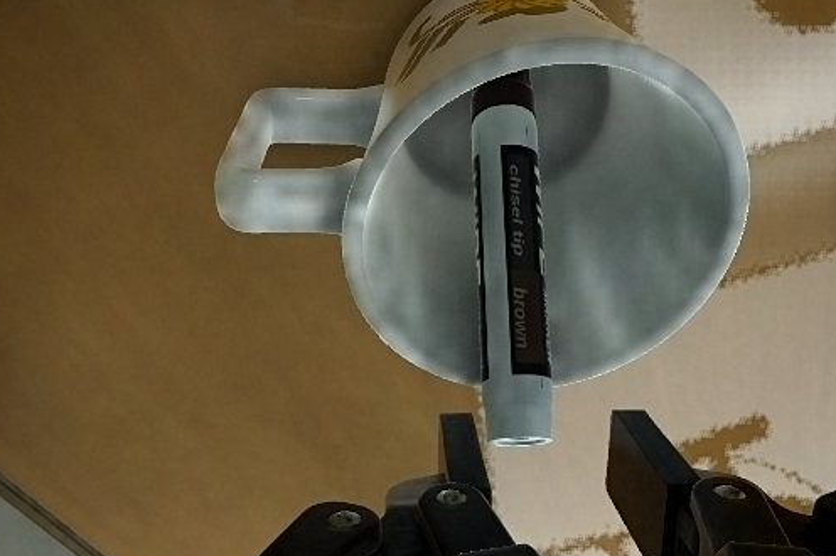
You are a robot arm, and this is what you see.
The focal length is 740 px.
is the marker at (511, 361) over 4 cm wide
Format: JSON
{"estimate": false}
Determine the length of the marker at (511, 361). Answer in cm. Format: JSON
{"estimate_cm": 9.4}
